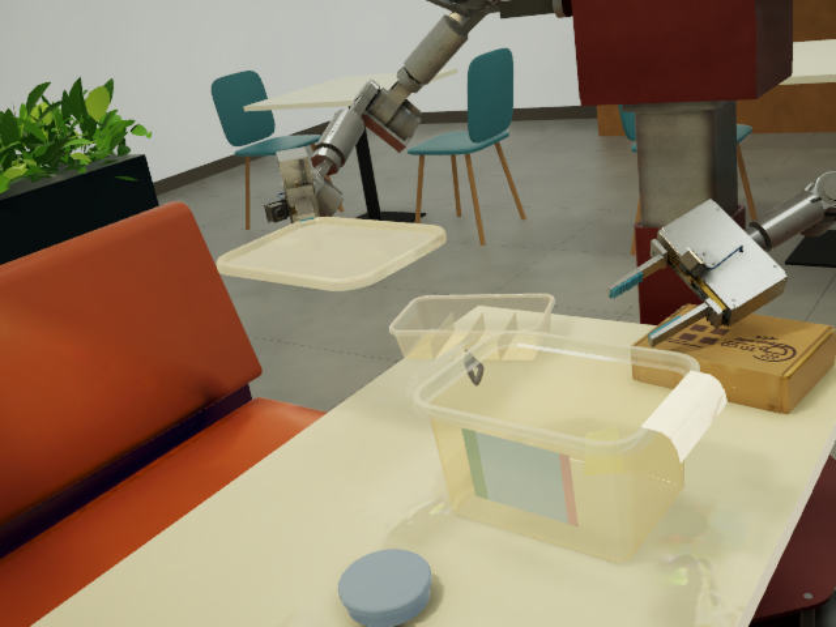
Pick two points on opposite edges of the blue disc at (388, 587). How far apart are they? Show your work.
Physical size ≈ 8.5 cm
Endpoints: (338, 587), (429, 587)
Apparent size = 429 - 338 = 91 px
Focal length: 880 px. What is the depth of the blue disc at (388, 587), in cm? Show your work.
Distance = focal length · physical size / apparent size = 880 · 8.5 / 91 = 82.2 cm
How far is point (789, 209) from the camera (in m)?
1.097
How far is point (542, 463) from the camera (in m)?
0.815
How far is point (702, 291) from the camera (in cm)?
109.8
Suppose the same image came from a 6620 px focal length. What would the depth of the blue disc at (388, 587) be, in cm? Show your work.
Distance = focal length · physical size / apparent size = 6620 · 8.5 / 91 = 618.4 cm
